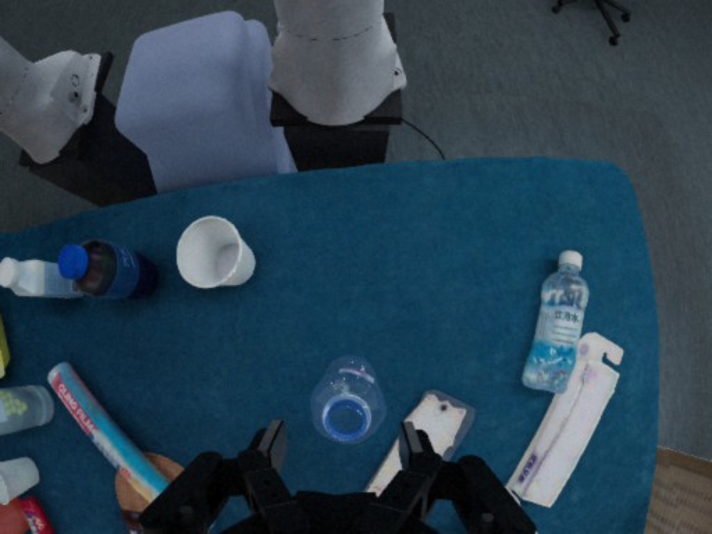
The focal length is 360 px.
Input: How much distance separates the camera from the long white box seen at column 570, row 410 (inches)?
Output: 14.1
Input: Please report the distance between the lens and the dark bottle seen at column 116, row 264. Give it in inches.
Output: 12.6
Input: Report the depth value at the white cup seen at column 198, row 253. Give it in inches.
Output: 14.7
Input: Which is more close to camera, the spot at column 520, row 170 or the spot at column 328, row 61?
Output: spot at column 328, row 61
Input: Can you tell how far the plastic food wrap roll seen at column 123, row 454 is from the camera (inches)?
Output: 13.6
